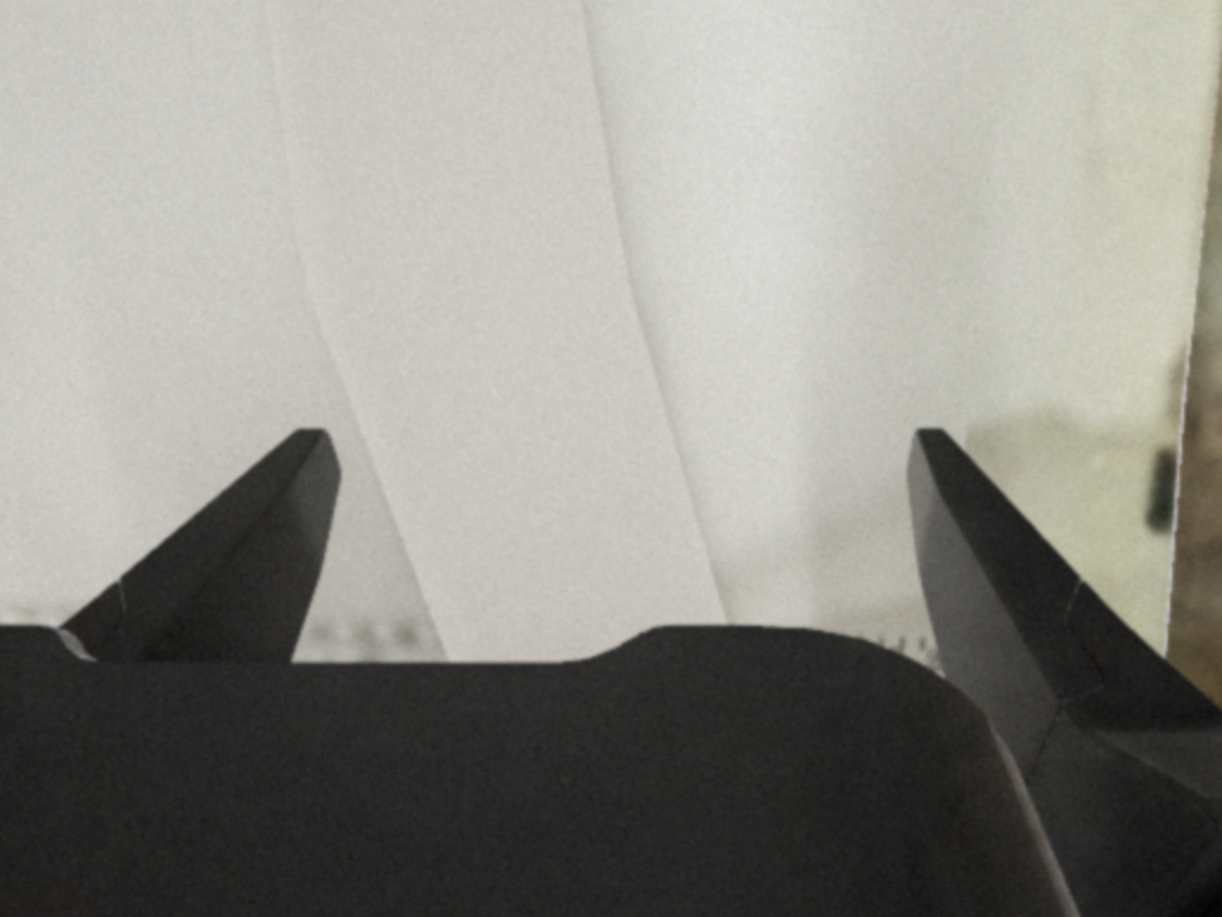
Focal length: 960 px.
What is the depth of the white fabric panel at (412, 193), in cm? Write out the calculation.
True size ≈ 7.2 cm
Edge pixels: (296, 218), (605, 152)
Size in the image = √((605 − 296)² + (218 − 152)²) = 316 px
Depth = focal length × true size / size in the image = 960 × 7.2 / 316 = 21.9 cm
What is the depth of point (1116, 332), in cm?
22.6
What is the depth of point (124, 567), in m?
0.232
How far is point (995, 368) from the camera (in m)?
0.227
